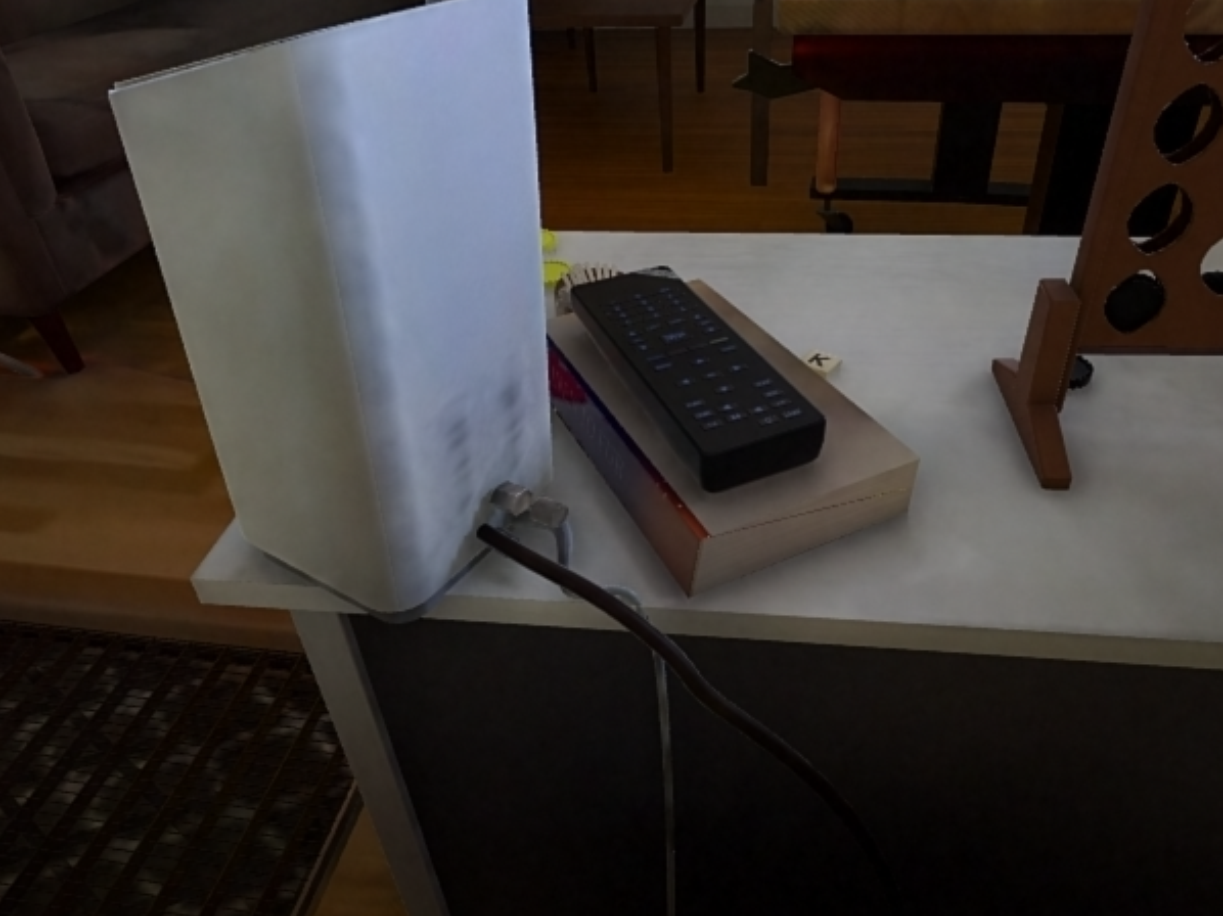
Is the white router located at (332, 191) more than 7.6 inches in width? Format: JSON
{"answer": false}
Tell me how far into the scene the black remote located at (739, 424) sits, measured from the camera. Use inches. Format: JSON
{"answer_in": 13.7}
